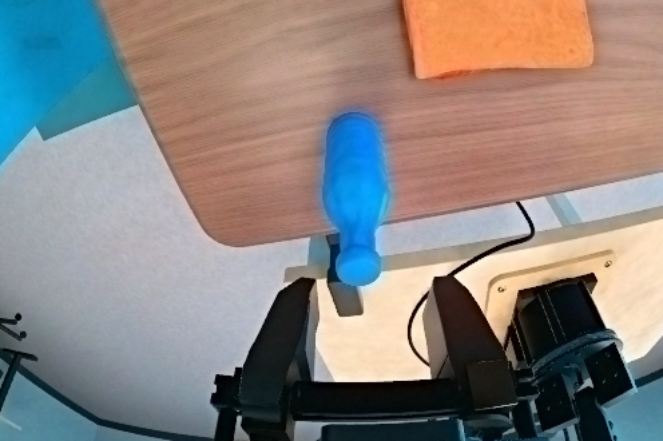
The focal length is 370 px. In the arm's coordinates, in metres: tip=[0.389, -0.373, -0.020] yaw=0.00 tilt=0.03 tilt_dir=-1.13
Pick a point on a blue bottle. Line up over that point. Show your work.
Blue bottle: pixel (352, 150)
Where the gripper would land: (370, 277)
Gap right in the picture ≈ -0.006 m
Gap up in the picture ≈ 0.018 m
Picture right, in the arm's axes = (cos(yaw), sin(yaw)) = (cos(0.00), sin(0.00)) = (1.000, 0.000)
Picture up, in the arm's axes = (-sin(yaw), cos(yaw)) = (0.000, 1.000)
Move = gap right × picture right + gap up × picture up = -0.006 × (1.000, 0.000) + 0.018 × (0.000, 1.000) = (-0.006, 0.018) m
New position = tip + move = (0.389, -0.373) + (-0.006, 0.018) = (0.383, -0.355) m
Length of the move = √((-0.006)² + 0.018²) = 0.019 m
Lined up before moving (within 0.02 m)? 0.019 < 0.02, so yes
